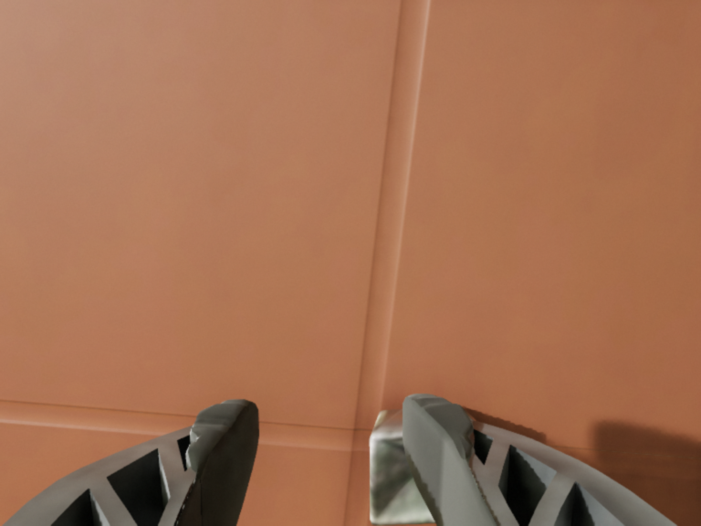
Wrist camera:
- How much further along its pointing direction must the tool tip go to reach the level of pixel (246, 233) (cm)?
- 4.4 centimetres.
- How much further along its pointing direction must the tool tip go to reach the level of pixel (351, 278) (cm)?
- 4.3 centimetres.
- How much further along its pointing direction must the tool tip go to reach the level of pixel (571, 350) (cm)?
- 4.3 centimetres.
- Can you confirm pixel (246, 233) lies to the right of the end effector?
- No.
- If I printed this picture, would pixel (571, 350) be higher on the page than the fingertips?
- Yes.
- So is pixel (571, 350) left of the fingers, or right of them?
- Right.
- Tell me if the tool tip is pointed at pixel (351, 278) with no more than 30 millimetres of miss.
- Yes.
